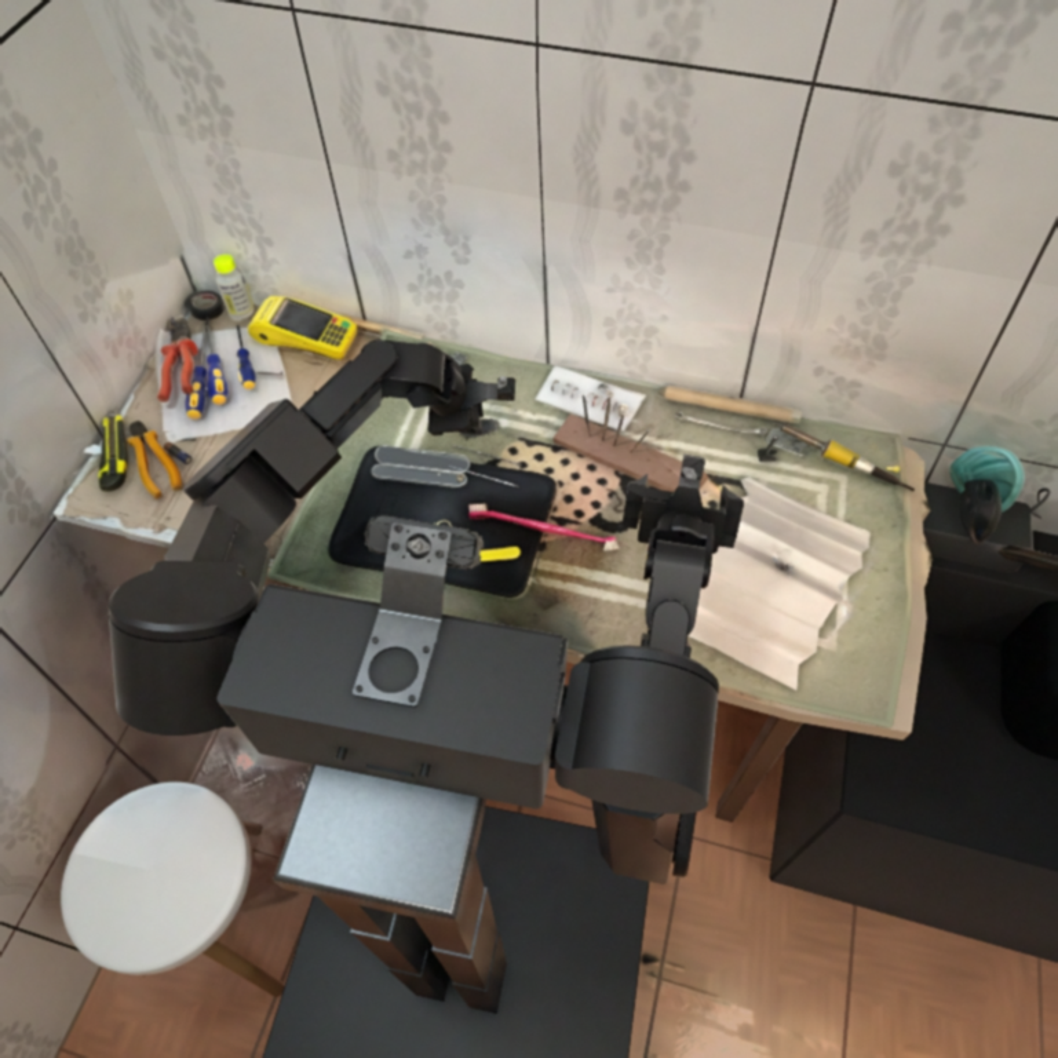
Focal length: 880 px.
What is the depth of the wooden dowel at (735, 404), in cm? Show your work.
Actual size ≈ 23.2 cm
Endpoints: (658, 390), (800, 417)
Size in pixels = sqrt((800 - 658)^2 + (417 - 390)^2) = 145 px
Distance = focal length * actual size / size in pixels = 880 * 23.2 / 145 = 140.8 cm
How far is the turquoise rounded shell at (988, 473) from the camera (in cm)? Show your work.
Actual size ≈ 10.6 cm
Endpoints: (956, 459), (1021, 488)
Size in pixels = sqrt((1021 - 956)^2 + (488 - 459)^2) = 71 px
Distance = focal length * actual size / size in pixels = 880 * 10.6 / 71 = 131.4 cm
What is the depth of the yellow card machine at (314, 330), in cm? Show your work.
Actual size ≈ 17.0 cm
Endpoints: (255, 315), (354, 340)
Size in pixels = sqrt((354 - 255)^2 + (340 - 315)^2) = 102 px
Distance = focal length * actual size / size in pixels = 880 * 17.0 / 102 = 146.7 cm
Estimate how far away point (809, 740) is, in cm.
178.3
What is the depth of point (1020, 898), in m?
1.52
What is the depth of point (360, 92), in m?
1.18
